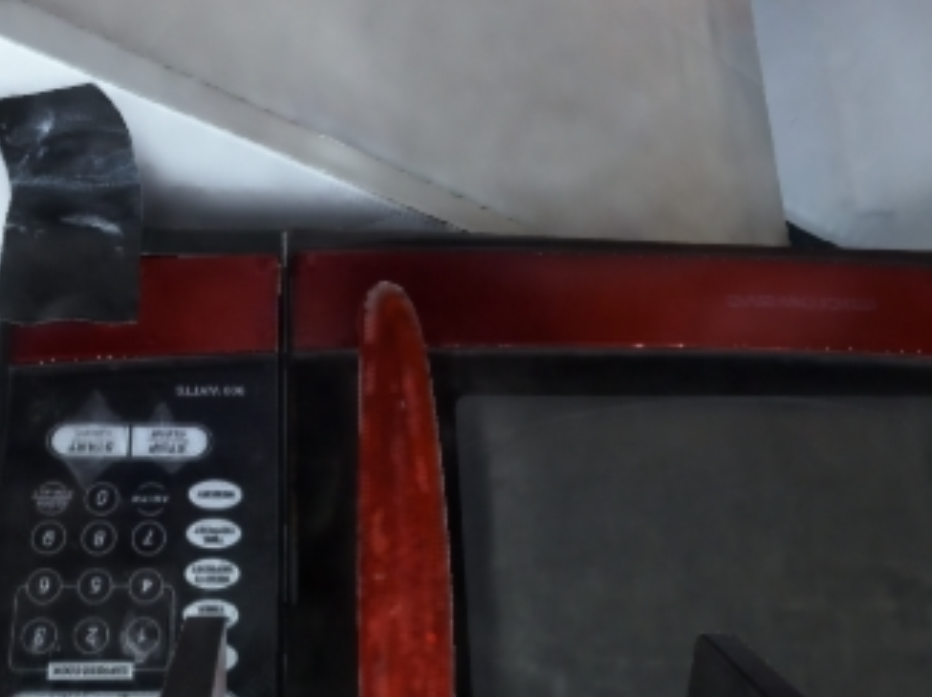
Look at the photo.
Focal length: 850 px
**Question:** How much further along its pointing direction must the tool tip go to reach the level of the point at (x=61, y=107)?
**Answer:** Ignoring sideways offset, the point at (x=61, y=107) is ahead of the fingertips along the approach axis by 15.0 cm.

**Question:** How much further along its pointing direction must the tool tip go to reach the level of the point at (x=256, y=563)?
**Answer:** Ignoring sideways offset, the point at (x=256, y=563) is ahead of the fingertips along the approach axis by 10.7 cm.

**Question:** How much further along its pointing direction must the tool tip go to reach the level of the point at (x=184, y=454)?
**Answer:** Ignoring sideways offset, the point at (x=184, y=454) is ahead of the fingertips along the approach axis by 12.6 cm.

**Question:** I'm the arm. In my wrist camera, how far is the point at (x=61, y=107) above or below where I'm pointing?
**Answer:** The gripper's vertical error to the point at (x=61, y=107), expressed in its own frame, is 12.2 cm up.

**Question:** To aim at the point at (x=184, y=454), where should the TCP go, across and up or down?
**Answer:** Before approaching the point at (x=184, y=454), the arm must first move 6.8 cm left and 1.0 cm up.

**Question:** My fingers vs the point at (x=61, y=107): how far apart, left to right?
**Answer:** I need to move sideways to line up with the point at (x=61, y=107), and the move is 10.6 cm left.

**Question:** The point at (x=256, y=563), left or right of the fingertips, and how much?
**Answer:** The lateral move that lines the hand up with the point at (x=256, y=563) is 4.4 cm left.

